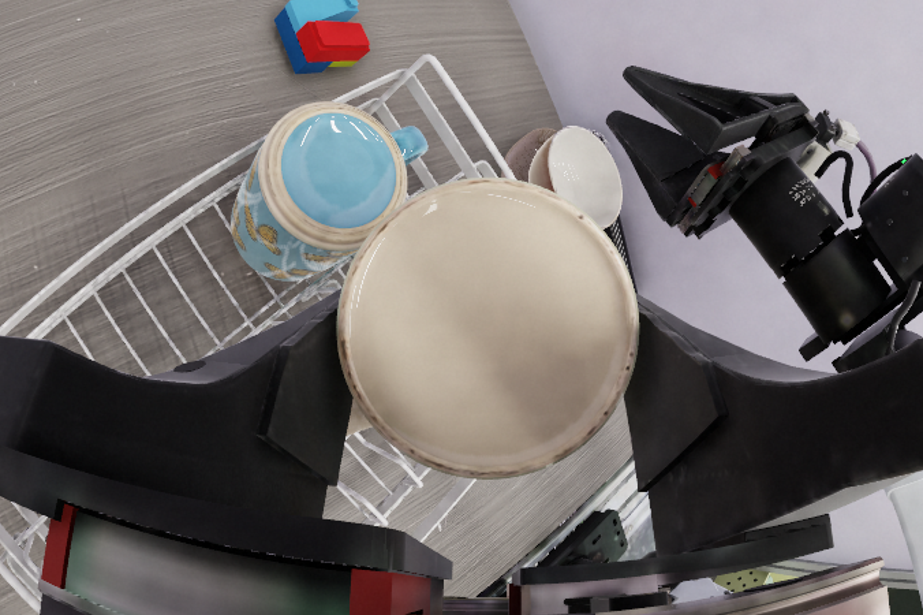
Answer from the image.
the white wire dish rack at (81, 295) horizontal side vs hand: left
fingertip proximity the blue mug at (331, 166) or the blue block at (311, 7): the blue mug
the red block at (335, 45) side relative to gripper (left/right): left
depth at the red block at (335, 45): 14.7 inches
TCP approach distance the white wire dish rack at (81, 295): 1.8 inches
